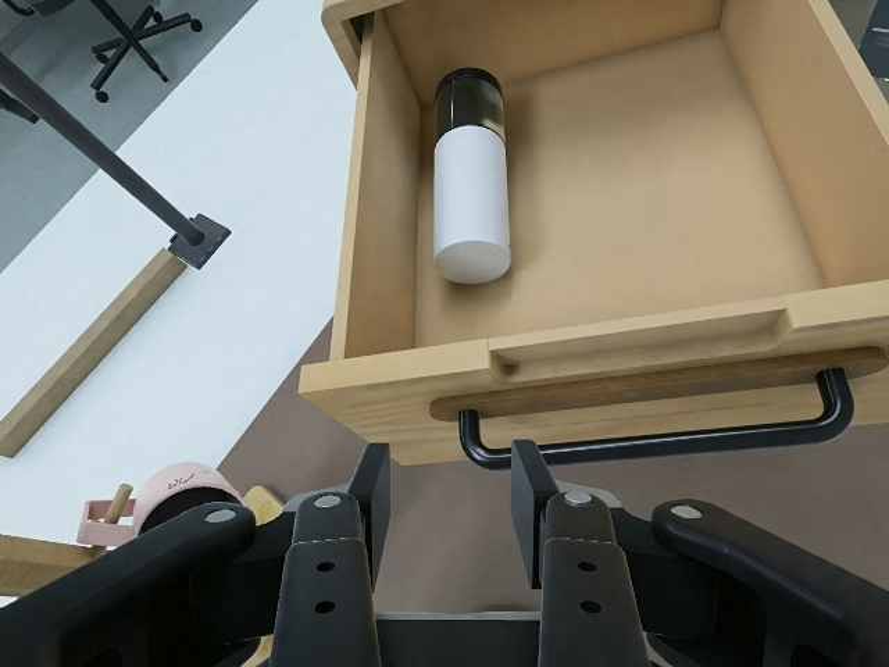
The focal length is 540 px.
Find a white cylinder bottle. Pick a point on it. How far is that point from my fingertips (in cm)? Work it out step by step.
Where the fingertips would meet: pixel (450, 476), depth ≈ 15.1 cm
White cylinder bottle: pixel (468, 225), depth ≈ 38.4 cm
Forward = object depth − fingertip depth = 38.4 − 15.1 = 23.3 cm
Right of the fingertips ≈ 1.6 cm
Down from the fingertips ≈ -11.6 cm
Distance = √(forward² + right² + down²) = √(23.3² + 1.6² + (-11.6)²) = 26.1 cm
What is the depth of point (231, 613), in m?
0.095
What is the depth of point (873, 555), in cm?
42.7
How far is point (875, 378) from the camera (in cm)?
25.7
